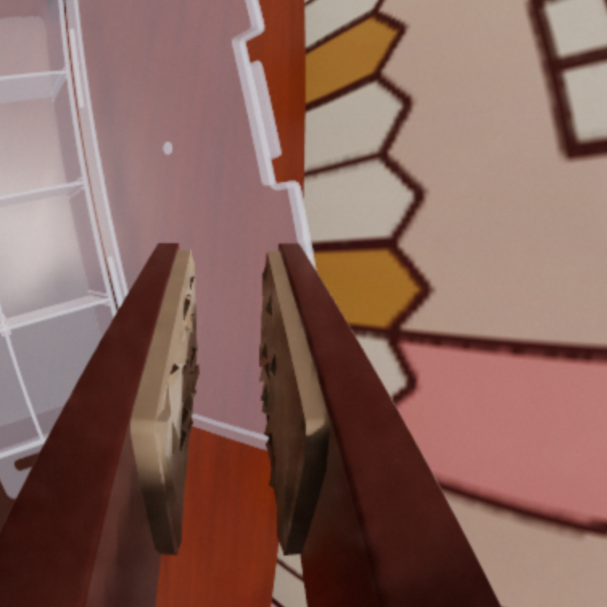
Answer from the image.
How far is point (158, 266) from me, looking through this camera in cm? A rough figure will do. -> 6
Which is closer to where the photo was taken from, the clear plastic sorting box seen at (21, 303) or point (227, 601)? -> clear plastic sorting box seen at (21, 303)
Give me the depth of point (240, 456). Use cm. A rough figure will do. -> 17
